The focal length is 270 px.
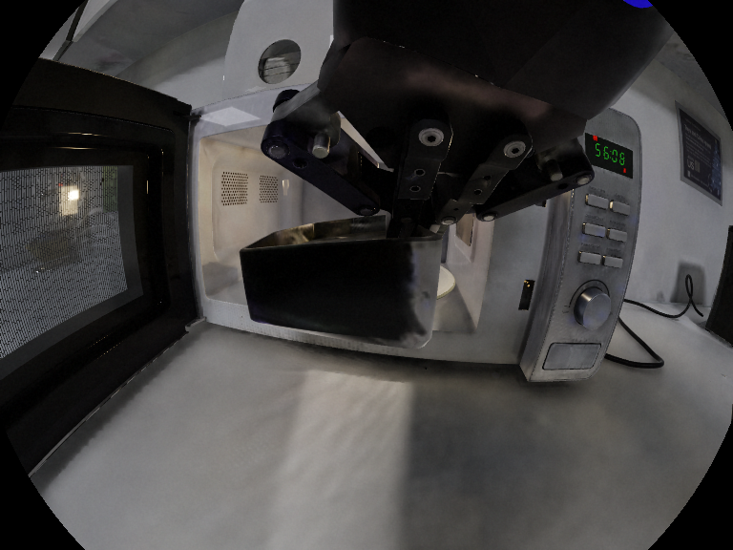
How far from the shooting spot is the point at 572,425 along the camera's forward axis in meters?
0.150

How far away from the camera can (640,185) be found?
0.432 ft

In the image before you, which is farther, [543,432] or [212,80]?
[212,80]

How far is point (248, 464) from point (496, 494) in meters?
0.150

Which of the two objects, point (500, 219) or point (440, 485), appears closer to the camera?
point (440, 485)

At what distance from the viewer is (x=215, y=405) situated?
17.1 centimetres

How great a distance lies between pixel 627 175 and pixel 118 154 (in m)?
0.411

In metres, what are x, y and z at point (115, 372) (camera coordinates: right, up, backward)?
(-0.198, -0.077, -0.139)

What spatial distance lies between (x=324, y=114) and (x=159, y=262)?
232 mm

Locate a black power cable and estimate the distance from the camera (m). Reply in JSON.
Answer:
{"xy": [619, 360], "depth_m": 0.214}

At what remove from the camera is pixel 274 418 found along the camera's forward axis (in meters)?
0.170

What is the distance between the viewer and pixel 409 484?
0.124 metres

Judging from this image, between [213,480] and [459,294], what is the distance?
0.988 ft

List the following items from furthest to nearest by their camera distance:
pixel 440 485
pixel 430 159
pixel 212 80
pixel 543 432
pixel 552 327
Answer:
1. pixel 212 80
2. pixel 552 327
3. pixel 543 432
4. pixel 440 485
5. pixel 430 159

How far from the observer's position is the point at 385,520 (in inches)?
3.93

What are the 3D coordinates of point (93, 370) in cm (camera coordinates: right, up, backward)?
(-19.9, -7.0, -11.6)

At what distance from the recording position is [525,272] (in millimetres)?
197

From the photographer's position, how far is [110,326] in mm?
150
